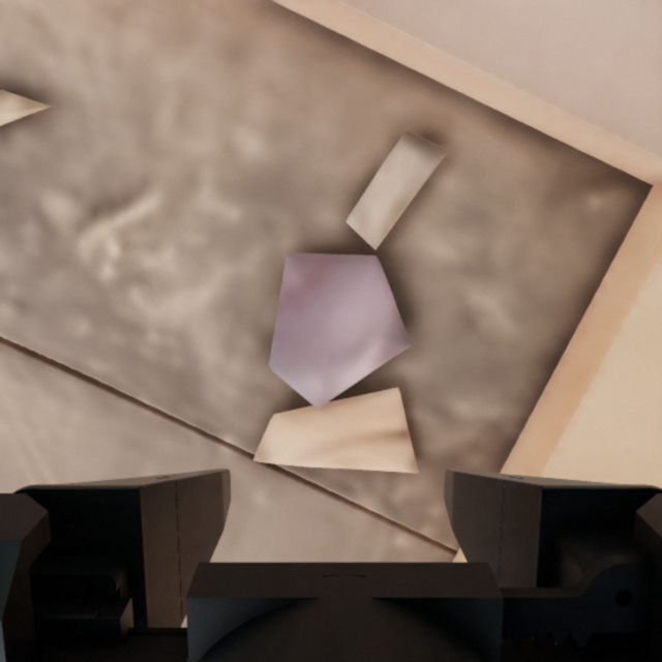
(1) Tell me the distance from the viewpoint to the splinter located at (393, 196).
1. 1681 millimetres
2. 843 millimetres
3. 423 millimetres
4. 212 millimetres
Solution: 4
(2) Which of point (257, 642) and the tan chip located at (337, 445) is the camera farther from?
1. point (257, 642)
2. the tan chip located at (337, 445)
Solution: 2
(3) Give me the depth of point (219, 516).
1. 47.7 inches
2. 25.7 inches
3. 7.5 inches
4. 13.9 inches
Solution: 3
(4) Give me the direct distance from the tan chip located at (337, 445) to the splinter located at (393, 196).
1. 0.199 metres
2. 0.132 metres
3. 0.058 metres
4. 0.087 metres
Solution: 4
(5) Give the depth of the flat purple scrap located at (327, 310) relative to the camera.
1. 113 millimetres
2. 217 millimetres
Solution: 2
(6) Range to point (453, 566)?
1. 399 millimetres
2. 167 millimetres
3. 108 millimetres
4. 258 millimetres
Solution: 3
